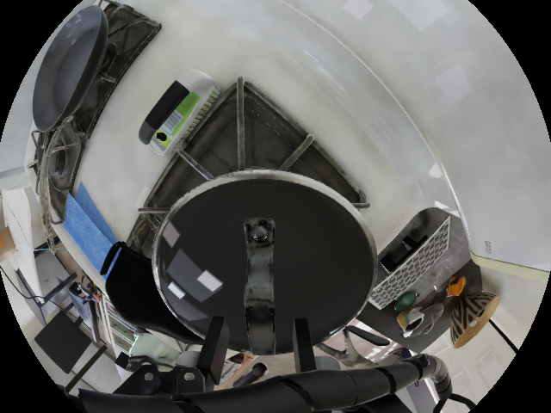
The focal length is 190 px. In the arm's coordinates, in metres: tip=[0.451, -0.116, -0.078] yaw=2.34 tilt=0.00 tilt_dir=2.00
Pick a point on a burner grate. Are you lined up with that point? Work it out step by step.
Burner grate: pixel (364, 205)
Going straight down, the gripper lands at: (262, 304)
Gap right in the picture: about 0.107 m
Gap up in the picture: about 0.043 m
Picture right, in the arm's axes = (cos(yaw), sin(yaw)) = (cos(2.34), sin(2.34)) = (-0.696, 0.718)
Picture up, in the arm's axes = (-sin(yaw), cos(yaw)) = (-0.718, -0.696)
Move = gap right * picture right + gap up * picture up = 0.107 * (-0.696, 0.718) + 0.043 * (-0.718, -0.696) = (-0.105, 0.047) m
Target = tip + move = (0.451, -0.116) + (-0.105, 0.047) = (0.346, -0.069) m
Length of the move = sqrt((-0.105)^2 + 0.047^2) = 0.115 m
Lined up (within 0.02 m)? 0.115 >= 0.02, so no
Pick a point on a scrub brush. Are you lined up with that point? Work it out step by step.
Scrub brush: pixel (179, 111)
Going straight down, the gripper lands at: (262, 304)
Gap right in the picture: about -0.096 m
Gap up in the picture: about 0.148 m
Picture right, in the arm's axes = (cos(yaw), sin(yaw)) = (cos(2.34), sin(2.34)) = (-0.696, 0.718)
Picture up, in the arm's axes = (-sin(yaw), cos(yaw)) = (-0.718, -0.696)
Move = gap right * picture right + gap up * picture up = -0.096 * (-0.696, 0.718) + 0.148 * (-0.718, -0.696) = (-0.039, -0.172) m
Target = tip + move = (0.451, -0.116) + (-0.039, -0.172) = (0.412, -0.288) m
Length of the move = sqrt((-0.039)^2 + (-0.172)^2) = 0.176 m
Lined up (within 0.02 m)? 0.176 >= 0.02, so no
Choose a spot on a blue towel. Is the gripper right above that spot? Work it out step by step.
Blue towel: pixel (96, 241)
Going straight down, the gripper lands at: (262, 304)
Gap right in the picture: about -0.318 m
Gap up in the picture: about -0.032 m, after correcting for the viewing angle (in raw pixels, the point is above the landing spot)
Picture right, in the arm's axes = (cos(yaw), sin(yaw)) = (cos(2.34), sin(2.34)) = (-0.696, 0.718)
Picture up, in the arm's axes = (-sin(yaw), cos(yaw)) = (-0.718, -0.696)
Move = gap right * picture right + gap up * picture up = -0.318 * (-0.696, 0.718) + (-0.032) * (-0.718, -0.696) = (0.244, -0.206) m
Target = tip + move = (0.451, -0.116) + (0.244, -0.206) = (0.695, -0.322) m
Length of the move = sqrt(0.244^2 + (-0.206)^2) = 0.319 m
Lined up (within 0.02 m)? 0.319 >= 0.02, so no
